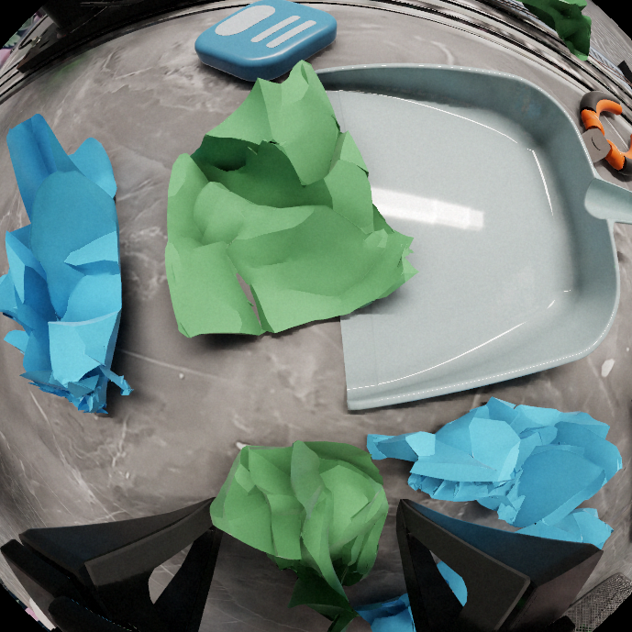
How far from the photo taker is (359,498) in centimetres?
8.1

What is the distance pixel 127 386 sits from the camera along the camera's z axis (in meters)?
0.07

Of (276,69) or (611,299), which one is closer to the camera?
(611,299)

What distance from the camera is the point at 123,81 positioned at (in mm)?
100

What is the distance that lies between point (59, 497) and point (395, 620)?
0.20 metres

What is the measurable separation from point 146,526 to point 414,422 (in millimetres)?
91

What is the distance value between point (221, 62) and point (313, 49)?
4.2 cm

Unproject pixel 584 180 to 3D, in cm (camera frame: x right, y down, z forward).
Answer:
(11.0, -5.6, 7.1)

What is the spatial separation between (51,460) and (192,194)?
161 mm

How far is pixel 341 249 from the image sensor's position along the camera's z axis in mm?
86

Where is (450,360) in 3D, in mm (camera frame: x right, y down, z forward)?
(47, 15, 92)

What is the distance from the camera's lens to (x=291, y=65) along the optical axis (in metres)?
0.09

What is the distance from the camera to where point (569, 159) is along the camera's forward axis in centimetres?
7.6

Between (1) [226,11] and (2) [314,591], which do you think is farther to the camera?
(1) [226,11]

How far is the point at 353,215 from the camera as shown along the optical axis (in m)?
0.09

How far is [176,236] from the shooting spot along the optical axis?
8.3 cm
